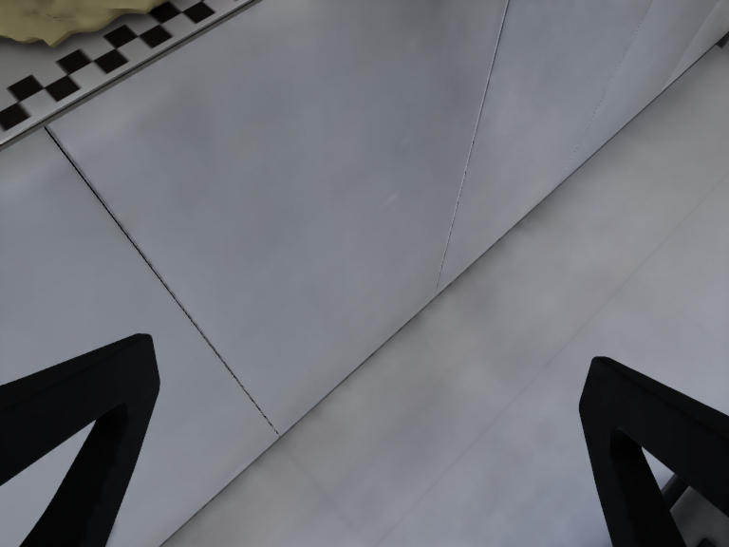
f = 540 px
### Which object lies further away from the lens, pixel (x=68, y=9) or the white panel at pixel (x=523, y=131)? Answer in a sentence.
My answer is the white panel at pixel (x=523, y=131).

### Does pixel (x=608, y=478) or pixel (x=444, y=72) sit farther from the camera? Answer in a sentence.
Pixel (x=444, y=72) is deeper.

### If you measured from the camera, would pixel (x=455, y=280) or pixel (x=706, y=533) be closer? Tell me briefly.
pixel (x=706, y=533)

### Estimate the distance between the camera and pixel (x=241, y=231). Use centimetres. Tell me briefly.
Around 44.7 centimetres.

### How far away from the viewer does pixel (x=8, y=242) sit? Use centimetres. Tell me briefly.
29.5 centimetres, roughly.

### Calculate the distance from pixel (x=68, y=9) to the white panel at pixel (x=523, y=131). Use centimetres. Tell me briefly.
Around 64.0 centimetres.

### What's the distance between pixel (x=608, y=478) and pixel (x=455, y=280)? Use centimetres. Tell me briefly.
About 111.8 centimetres, straight-line.

